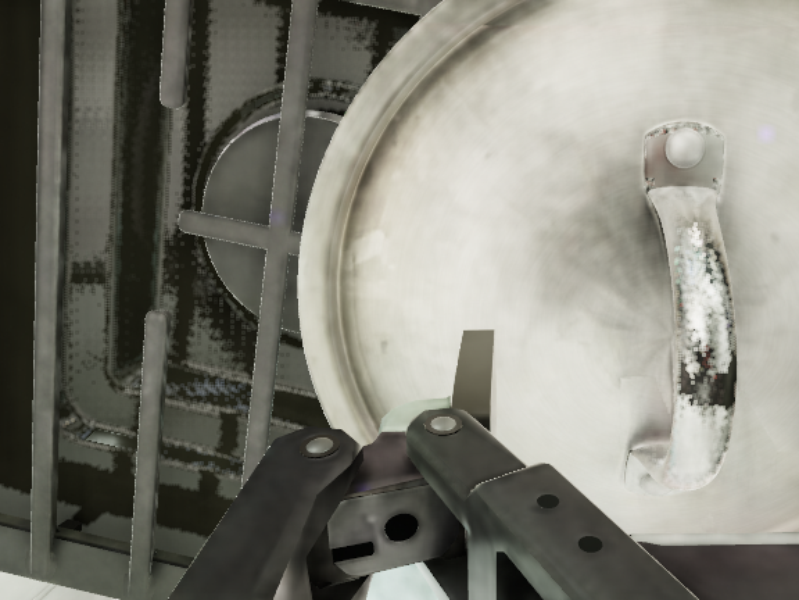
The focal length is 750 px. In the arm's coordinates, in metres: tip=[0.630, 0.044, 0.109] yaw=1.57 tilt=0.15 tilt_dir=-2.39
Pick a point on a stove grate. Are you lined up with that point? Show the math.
Stove grate: at (28, 554)
Where the gripper would land: (639, 329)
Offset right in the image: about -0.284 m
Offset up in the image: about -0.161 m
Image right, in the arm's axes = (cos(yaw), sin(yaw)) = (cos(1.57), sin(1.57)) = (0.001, 1.000)
Image up, in the arm's axes = (-sin(yaw), cos(yaw)) = (-1.000, 0.001)
Move = offset right * image right + offset up * image up = -0.284 * (0.001, 1.000) + (-0.161) * (-1.000, 0.001) = (0.161, -0.284) m
New position = tip + move = (0.630, 0.044) + (0.161, -0.284) = (0.791, -0.240) m
Distance to move = sqrt(0.161^2 + (-0.284)^2) = 0.326 m
Lined up (within 0.02 m)? 0.326 >= 0.02, so no
